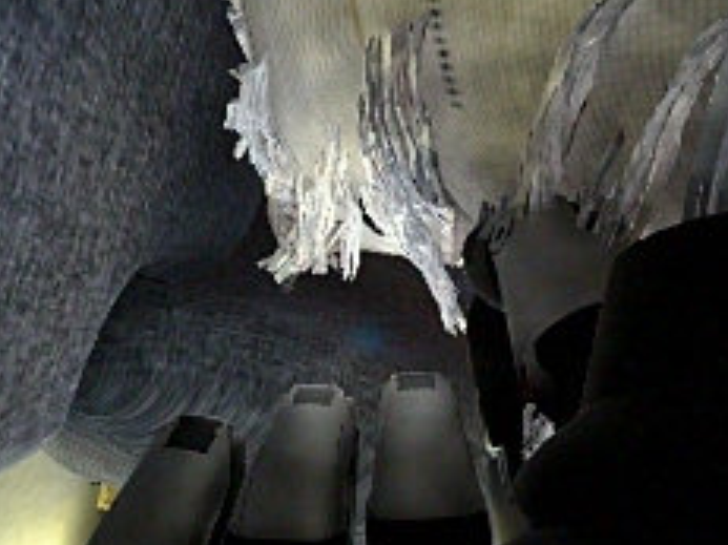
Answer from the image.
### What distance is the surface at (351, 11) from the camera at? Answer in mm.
about 106 millimeters

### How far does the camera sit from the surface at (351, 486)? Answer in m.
about 0.090 meters

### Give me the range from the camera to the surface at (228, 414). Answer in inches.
about 10.0 inches

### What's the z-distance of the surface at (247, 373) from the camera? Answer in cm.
about 26.1 centimeters

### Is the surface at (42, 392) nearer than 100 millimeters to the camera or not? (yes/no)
no

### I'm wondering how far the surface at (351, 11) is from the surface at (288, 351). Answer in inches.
about 7.4 inches

